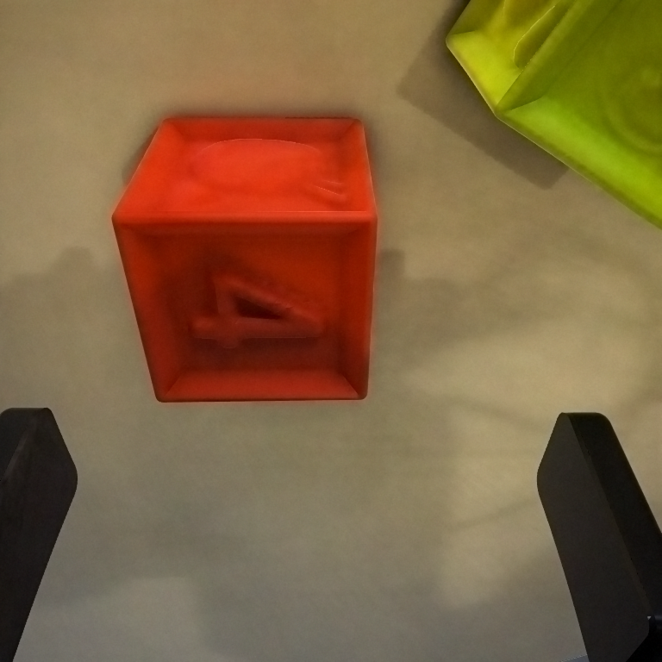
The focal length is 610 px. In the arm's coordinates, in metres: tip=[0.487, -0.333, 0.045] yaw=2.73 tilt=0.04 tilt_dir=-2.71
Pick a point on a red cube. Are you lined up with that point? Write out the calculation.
Red cube: at (278, 226)
Spot straight below the gripper: (306, 298)
Error right in the picture ≈ -0.005 m
Error up in the picture ≈ 0.022 m
Picture right, in the arm's axes = (cos(yaw), sin(yaw)) = (cos(2.73), sin(2.73)) = (-0.916, 0.400)
Picture up, in the arm's axes = (-sin(yaw), cos(yaw)) = (-0.400, -0.916)
Move = error right · picture right + error up · picture up = -0.005 · (-0.916, 0.400) + 0.022 · (-0.400, -0.916) = (-0.004, -0.022) m
Target = tip + move = (0.487, -0.333) + (-0.004, -0.022) = (0.483, -0.355) m
Distance to move = √((-0.004)² + (-0.022)²) = 0.022 m
Lined up (within 0.02 m)? 0.022 ≥ 0.02, so no
